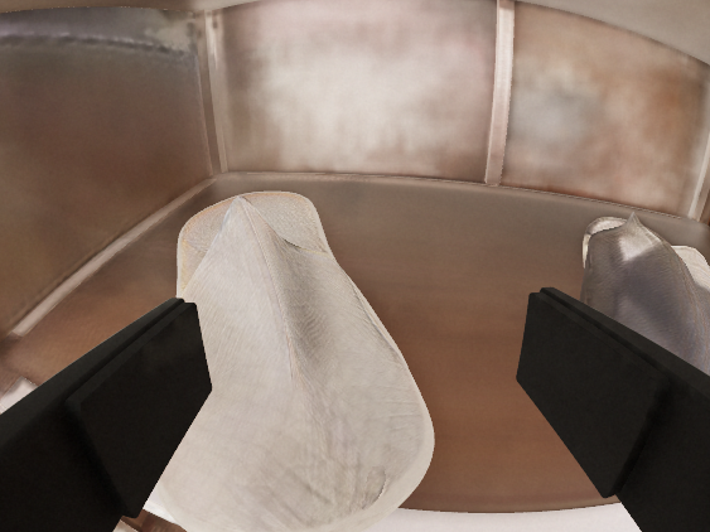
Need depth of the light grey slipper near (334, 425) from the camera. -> About 10 centimeters
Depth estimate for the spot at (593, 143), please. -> About 36 centimeters
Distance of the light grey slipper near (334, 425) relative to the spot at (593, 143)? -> About 45 centimeters
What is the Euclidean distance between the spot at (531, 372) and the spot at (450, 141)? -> About 38 centimeters
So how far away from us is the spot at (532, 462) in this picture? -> About 12 centimeters
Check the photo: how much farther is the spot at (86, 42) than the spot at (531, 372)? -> About 13 centimeters
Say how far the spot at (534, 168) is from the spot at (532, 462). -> About 38 centimeters
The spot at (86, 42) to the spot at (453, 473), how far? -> About 40 centimeters
